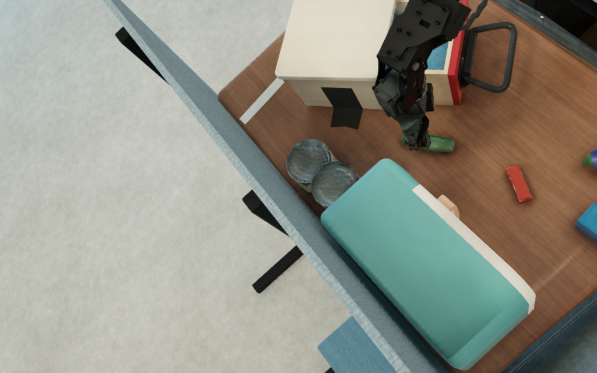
Question: What is the distance between the camera and the teal toy box near (443, 281) in millimeters?
Answer: 521 millimeters

Question: Of the two, the point at (156, 85) and the red toy brick near (520, 192), which one is farther back?
Answer: The point at (156, 85)

Question: how far the drawer near (457, 71) from the point at (376, 89)
[millimeters]
Answer: 164 millimeters

Question: Which object has the greater depth, the point at (47, 279) or the drawer near (457, 71)?
Answer: The point at (47, 279)

Question: The point at (376, 89) is how far from the camera in millimeters?
Answer: 576 millimeters

